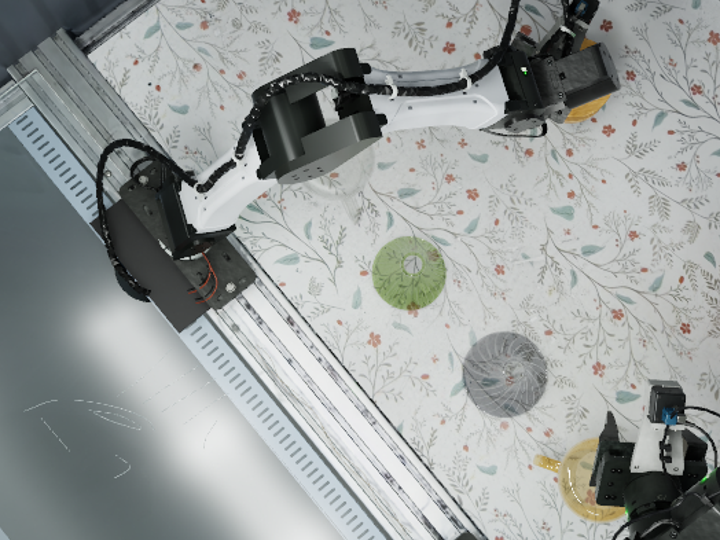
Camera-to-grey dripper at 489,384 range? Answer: 1.41 meters
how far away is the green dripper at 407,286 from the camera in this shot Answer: 1.42 meters
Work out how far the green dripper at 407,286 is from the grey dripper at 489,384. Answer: 0.16 meters
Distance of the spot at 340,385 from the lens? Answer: 1.46 meters
